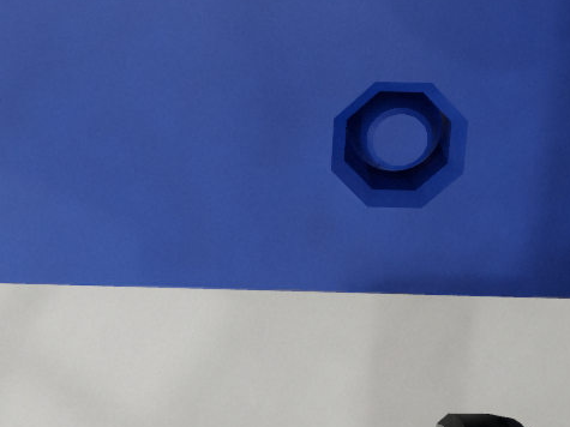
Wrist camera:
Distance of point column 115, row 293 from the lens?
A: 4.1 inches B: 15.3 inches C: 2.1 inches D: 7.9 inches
D
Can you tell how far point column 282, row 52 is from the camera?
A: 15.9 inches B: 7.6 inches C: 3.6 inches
C
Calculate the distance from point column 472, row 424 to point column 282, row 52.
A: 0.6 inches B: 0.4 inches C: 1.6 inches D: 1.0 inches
C
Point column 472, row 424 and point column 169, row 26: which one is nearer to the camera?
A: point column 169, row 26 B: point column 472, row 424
A
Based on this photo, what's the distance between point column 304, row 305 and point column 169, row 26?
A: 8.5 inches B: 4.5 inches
B
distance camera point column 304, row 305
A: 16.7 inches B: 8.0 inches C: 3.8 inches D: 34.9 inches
B
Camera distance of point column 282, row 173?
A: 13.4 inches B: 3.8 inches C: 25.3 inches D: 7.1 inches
B
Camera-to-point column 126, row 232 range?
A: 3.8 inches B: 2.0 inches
A
